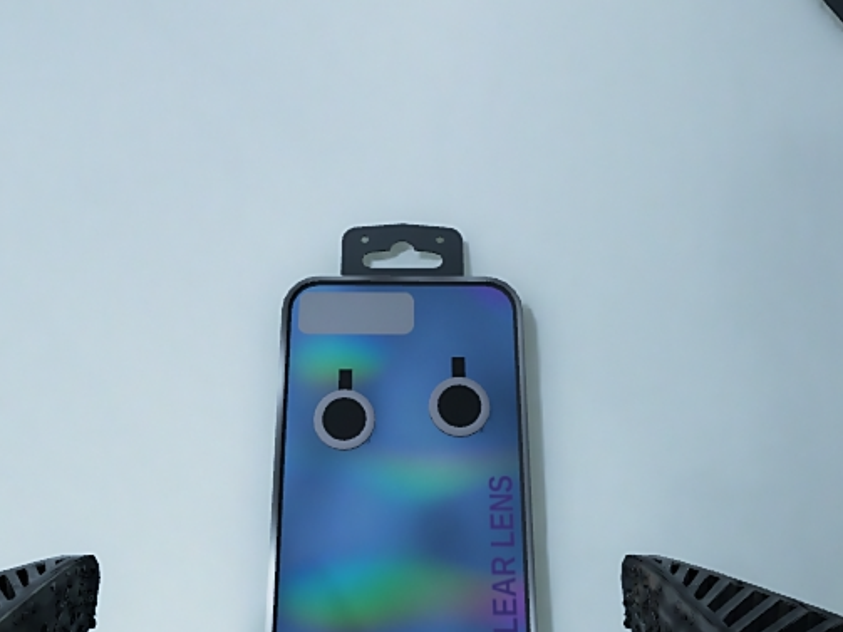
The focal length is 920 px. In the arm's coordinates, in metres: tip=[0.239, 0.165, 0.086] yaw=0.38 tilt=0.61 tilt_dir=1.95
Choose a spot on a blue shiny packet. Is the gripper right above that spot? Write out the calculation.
Blue shiny packet: at (369, 575)
Going straight down, the gripper lands at: (370, 561)
Error right in the image ≈ 0.000 m
Error up in the image ≈ -0.003 m
Image right, in the arm's axes = (cos(yaw), sin(yaw)) = (cos(0.38), sin(0.38)) = (0.929, 0.371)
Image up, in the arm's axes = (-sin(yaw), cos(yaw)) = (-0.371, 0.929)
Move = error right · image right + error up · image up = 0.000 · (0.929, 0.371) + (-0.003) · (-0.371, 0.929) = (0.001, -0.003) m
Goal = tip + move = (0.239, 0.165) + (0.001, -0.003) = (0.240, 0.162) m
Distance to move = √(0.001² + (-0.003)²) = 0.003 m
Lined up (within 0.02 m)? 0.003 < 0.02, so yes
